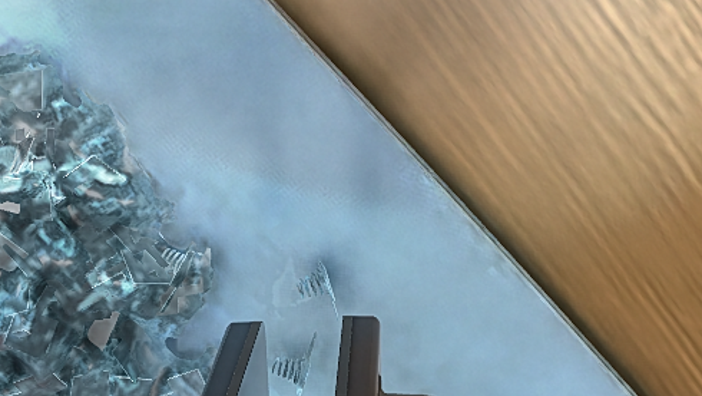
What's the distance to the spot at (694, 155) from the camera position?
about 20.0 centimeters
Where along the depth axis is the spot at (282, 322), counting from the camera?
about 20.7 centimeters
Range to the spot at (128, 233)?
about 19.7 centimeters
The spot at (111, 302) — depth?
about 19.5 centimeters
Please tell me the depth of the spot at (314, 200) as seen from the camera.
about 19.8 centimeters
distance camera the spot at (59, 373)
about 19.6 centimeters
